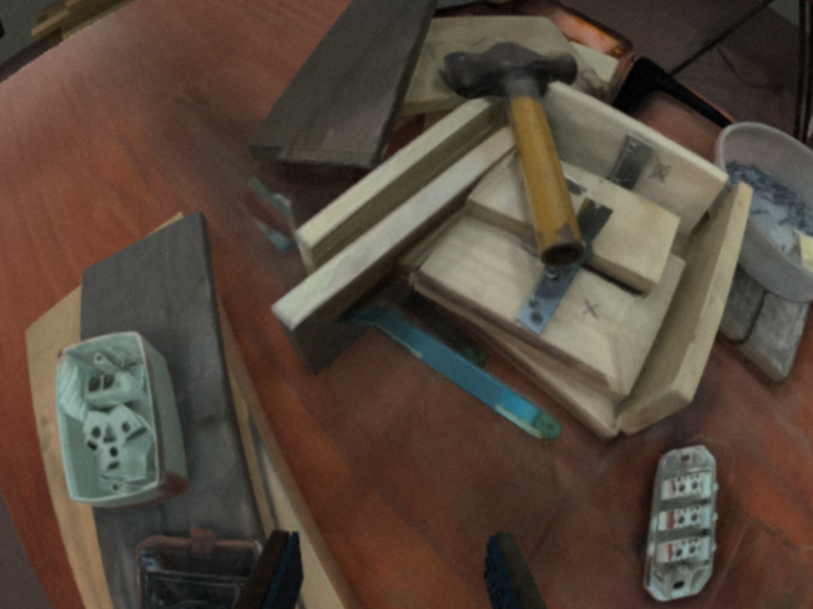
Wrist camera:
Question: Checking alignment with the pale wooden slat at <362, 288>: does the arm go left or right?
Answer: Left.

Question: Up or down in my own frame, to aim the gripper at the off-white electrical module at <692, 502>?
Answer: Down.

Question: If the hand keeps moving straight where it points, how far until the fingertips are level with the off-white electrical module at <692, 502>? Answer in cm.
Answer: 10.0 cm.

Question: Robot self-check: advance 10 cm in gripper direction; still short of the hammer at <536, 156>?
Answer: Yes.

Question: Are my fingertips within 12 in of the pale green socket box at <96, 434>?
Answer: Yes.

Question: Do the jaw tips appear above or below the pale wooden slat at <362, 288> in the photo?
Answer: Below.

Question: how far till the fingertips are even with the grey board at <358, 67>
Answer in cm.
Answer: 23.2 cm.

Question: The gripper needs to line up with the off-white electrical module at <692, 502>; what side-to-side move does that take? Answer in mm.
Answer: Right by 189 mm.

